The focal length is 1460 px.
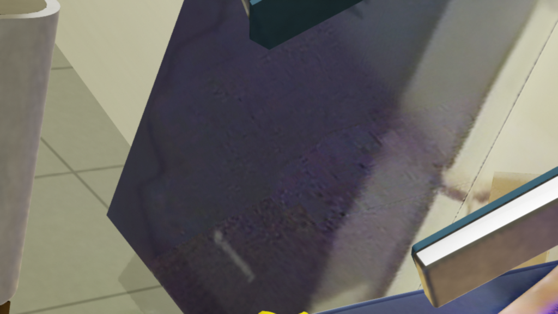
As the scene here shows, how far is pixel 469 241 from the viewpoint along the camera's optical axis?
0.351m

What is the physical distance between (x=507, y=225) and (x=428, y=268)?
0.071ft

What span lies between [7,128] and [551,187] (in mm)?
145

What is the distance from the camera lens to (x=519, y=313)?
0.793m

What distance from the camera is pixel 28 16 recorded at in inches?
15.08

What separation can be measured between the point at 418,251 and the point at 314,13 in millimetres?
101

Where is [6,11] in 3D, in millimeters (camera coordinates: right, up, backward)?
(-72, 38, -384)

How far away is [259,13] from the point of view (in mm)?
417

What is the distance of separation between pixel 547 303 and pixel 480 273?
0.464 meters

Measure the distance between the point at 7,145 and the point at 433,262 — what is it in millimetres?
122

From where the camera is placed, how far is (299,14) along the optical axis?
0.424 metres

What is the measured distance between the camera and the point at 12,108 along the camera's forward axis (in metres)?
0.390

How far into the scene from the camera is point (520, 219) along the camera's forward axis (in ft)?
1.154

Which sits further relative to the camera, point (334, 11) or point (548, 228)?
point (334, 11)

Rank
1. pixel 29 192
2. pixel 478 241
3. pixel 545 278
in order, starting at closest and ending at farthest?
1. pixel 478 241
2. pixel 29 192
3. pixel 545 278

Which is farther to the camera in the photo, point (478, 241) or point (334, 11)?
point (334, 11)

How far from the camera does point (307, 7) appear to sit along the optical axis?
1.389 ft

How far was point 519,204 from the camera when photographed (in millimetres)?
354

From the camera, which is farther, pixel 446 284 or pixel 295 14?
pixel 295 14

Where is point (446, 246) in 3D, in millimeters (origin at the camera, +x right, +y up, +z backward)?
(40, -22, -352)

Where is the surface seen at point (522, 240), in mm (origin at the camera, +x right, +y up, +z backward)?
(60, -20, -358)

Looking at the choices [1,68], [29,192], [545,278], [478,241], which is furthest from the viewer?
[545,278]
